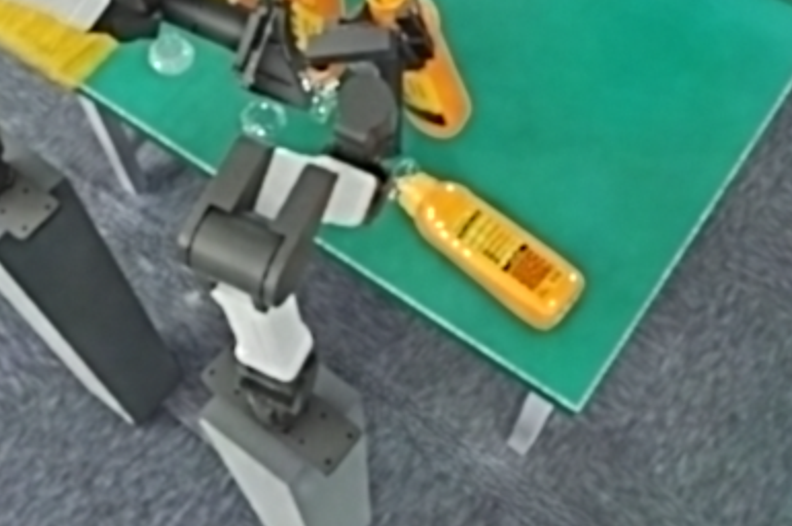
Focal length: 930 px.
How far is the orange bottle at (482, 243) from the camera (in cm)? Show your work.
True size ≈ 27.2 cm
Edge pixels: (407, 187), (568, 308)
Size in pixels = √((568 - 407)² + (308 - 187)²) = 201 px
Distance from the camera = focal length · true size / size in pixels = 930 · 27.2 / 201 = 125.9 cm
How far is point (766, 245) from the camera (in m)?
2.15
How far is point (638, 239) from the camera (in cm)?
129.6
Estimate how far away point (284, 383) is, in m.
0.97
